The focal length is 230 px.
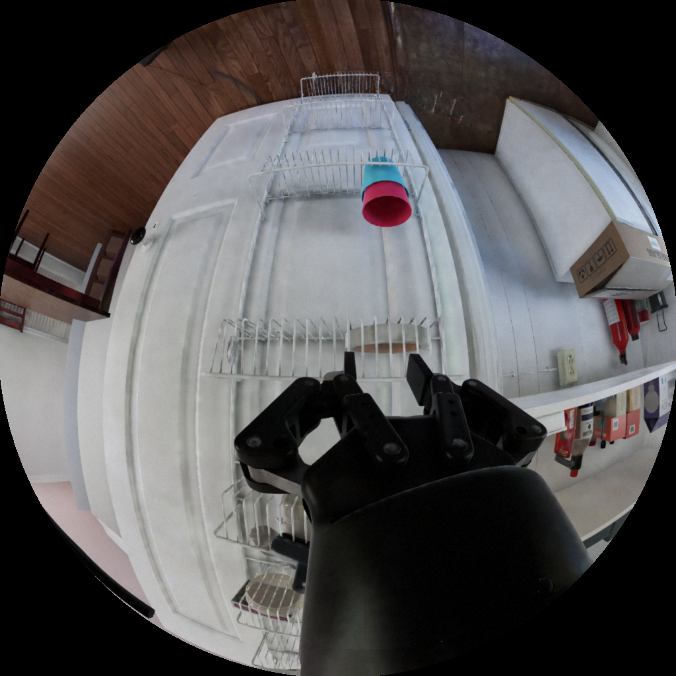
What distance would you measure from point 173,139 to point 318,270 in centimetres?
126.4

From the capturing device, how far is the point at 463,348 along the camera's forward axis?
0.33 metres

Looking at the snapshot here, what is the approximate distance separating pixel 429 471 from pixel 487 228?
0.96 metres

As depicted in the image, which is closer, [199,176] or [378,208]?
[378,208]

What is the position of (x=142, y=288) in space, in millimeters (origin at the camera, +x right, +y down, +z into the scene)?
(-454, -114, 403)

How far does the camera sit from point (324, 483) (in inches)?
2.48

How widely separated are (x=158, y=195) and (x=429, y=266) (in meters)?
1.72

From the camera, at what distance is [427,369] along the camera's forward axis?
0.460ft

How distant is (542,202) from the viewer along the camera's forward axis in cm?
55.5

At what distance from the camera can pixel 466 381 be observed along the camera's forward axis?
0.12 m

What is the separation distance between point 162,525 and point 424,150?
114.7 cm

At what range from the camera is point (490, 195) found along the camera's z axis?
2.404 feet

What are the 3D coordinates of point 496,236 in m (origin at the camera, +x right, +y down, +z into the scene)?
(0.603, -0.385, 0.691)

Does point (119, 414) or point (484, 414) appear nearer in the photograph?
point (484, 414)

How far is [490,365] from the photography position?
1.157ft

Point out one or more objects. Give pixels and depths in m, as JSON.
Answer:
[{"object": "pink cup", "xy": [385, 199], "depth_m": 0.355}, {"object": "cardboard box", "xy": [590, 279], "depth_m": 0.395}]

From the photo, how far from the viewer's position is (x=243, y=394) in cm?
33.2

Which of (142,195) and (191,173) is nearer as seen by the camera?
(191,173)
